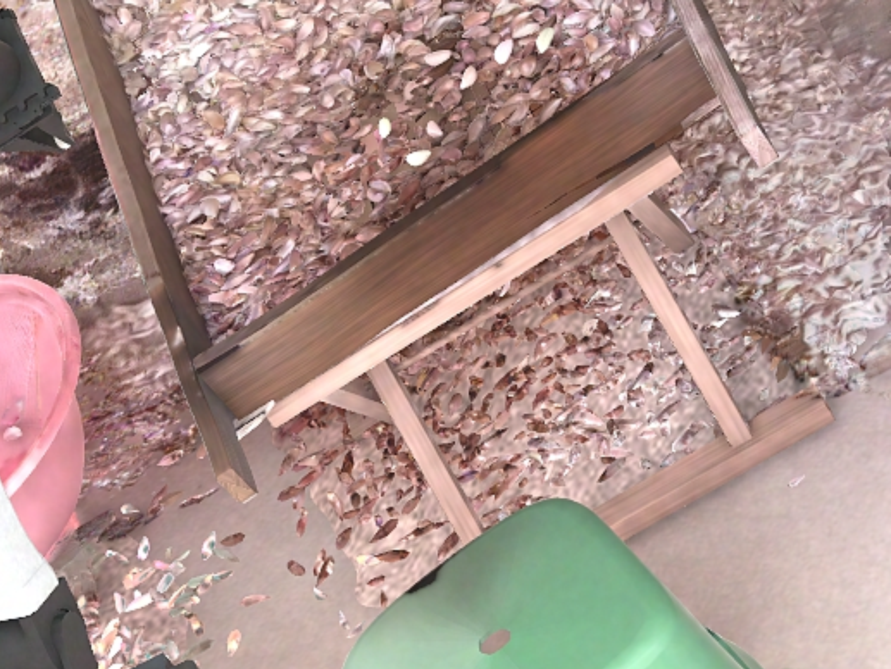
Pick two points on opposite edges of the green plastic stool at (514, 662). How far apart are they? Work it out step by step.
Real span ≈ 31.9 cm
Endpoints: (342, 662), (758, 662)
Apparent span = 758 − 342 = 416 px
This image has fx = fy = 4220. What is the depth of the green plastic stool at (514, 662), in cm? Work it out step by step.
Depth = focal length × real span ÷ apparent span = 4220 × 31.9 ÷ 416 = 323.6 cm
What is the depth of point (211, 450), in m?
3.278
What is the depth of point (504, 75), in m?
3.468
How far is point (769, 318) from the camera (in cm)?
358.2
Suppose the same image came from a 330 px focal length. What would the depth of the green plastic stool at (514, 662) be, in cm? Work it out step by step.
Depth = focal length × real span ÷ apparent span = 330 × 31.9 ÷ 416 = 25.3 cm
